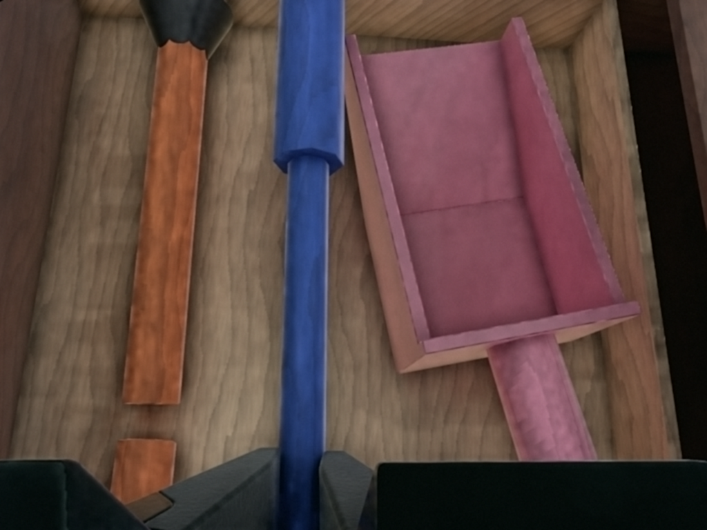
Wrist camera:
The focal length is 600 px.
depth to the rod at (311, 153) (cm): 12
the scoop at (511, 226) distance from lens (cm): 16
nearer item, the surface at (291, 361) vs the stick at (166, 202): surface at (291, 361)
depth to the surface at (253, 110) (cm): 17
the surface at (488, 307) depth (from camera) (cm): 16
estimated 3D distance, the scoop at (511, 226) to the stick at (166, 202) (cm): 9
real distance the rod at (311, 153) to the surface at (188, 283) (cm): 5
